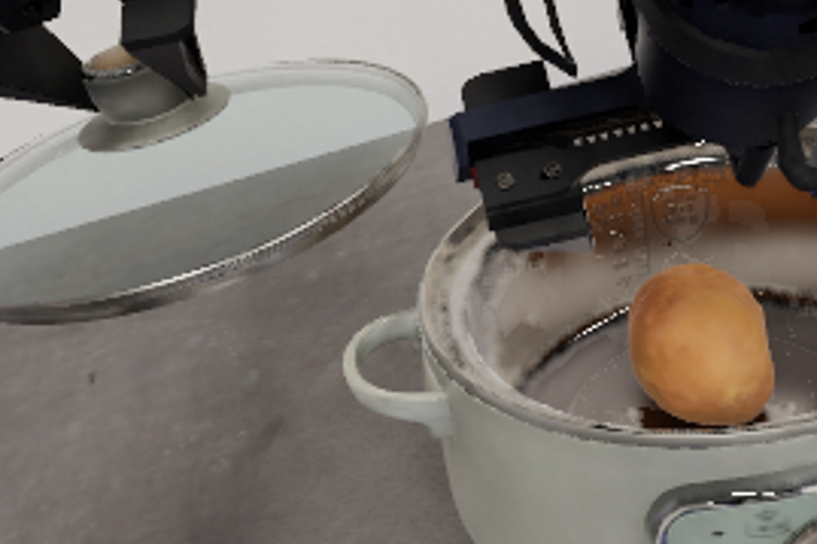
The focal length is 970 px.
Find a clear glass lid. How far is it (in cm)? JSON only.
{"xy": [268, 180], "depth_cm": 37.6}
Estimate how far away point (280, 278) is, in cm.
74.1
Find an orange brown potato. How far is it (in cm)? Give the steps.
Position in the image: (669, 351)
Edge pixels: (628, 344), (767, 344)
Apparent span = 767 - 628 = 139 px
True span ≈ 6.0 cm
Depth = focal length × true span / apparent span = 970 × 6.0 / 139 = 41.9 cm
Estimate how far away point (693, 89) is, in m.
0.247
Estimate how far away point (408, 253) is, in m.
0.729
